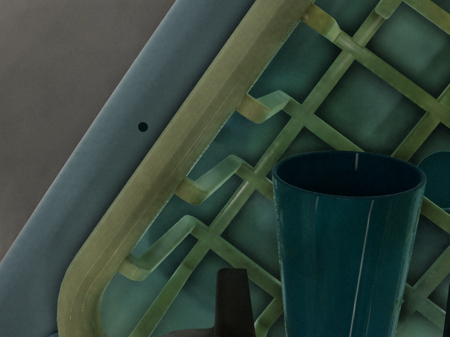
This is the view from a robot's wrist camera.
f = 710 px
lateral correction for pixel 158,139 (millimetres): left: 44
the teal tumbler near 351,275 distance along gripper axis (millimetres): 15
